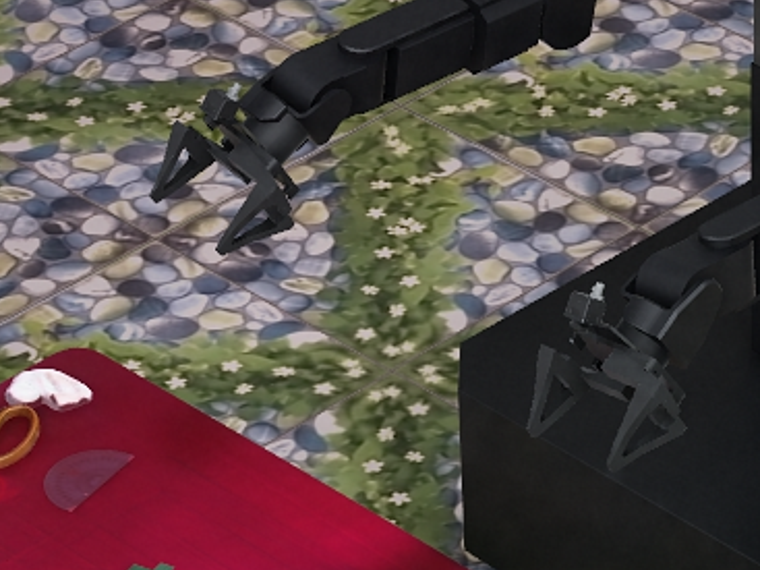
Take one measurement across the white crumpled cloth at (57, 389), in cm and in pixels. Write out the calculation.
Physical size ≈ 7.7 cm
Edge pixels: (10, 386), (90, 392)
Size in pixels = √((90 − 10)² + (392 − 386)²) = 80 px
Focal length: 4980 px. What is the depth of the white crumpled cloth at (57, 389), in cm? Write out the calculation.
Distance = focal length × physical size ÷ size in pixels = 4980 × 7.7 ÷ 80 = 479.3 cm
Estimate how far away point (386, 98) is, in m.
4.913
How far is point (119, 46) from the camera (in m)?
6.257
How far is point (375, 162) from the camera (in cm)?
600.6
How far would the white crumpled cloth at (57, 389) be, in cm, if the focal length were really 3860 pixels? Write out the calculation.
Distance = focal length × physical size ÷ size in pixels = 3860 × 7.7 ÷ 80 = 371.5 cm
